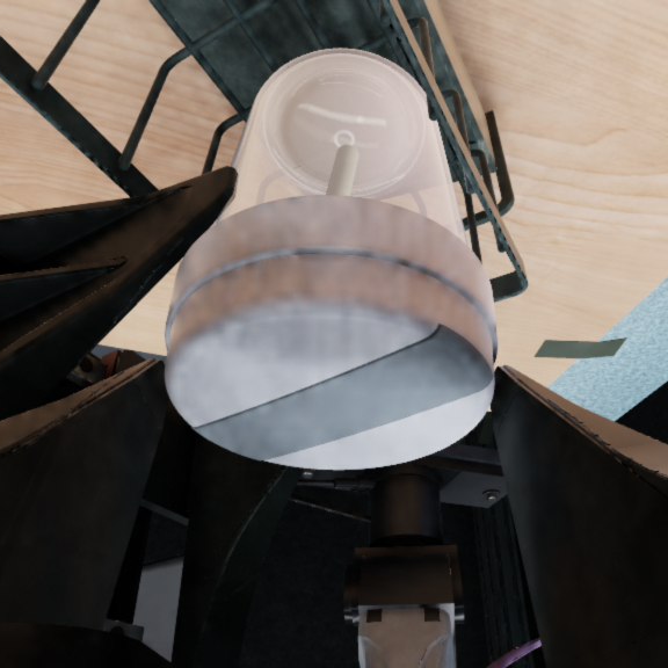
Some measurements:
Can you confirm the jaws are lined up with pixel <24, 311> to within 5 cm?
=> No.
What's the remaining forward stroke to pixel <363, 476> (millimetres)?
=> 123 mm.
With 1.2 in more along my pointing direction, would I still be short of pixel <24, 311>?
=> No.
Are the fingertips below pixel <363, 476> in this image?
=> No.
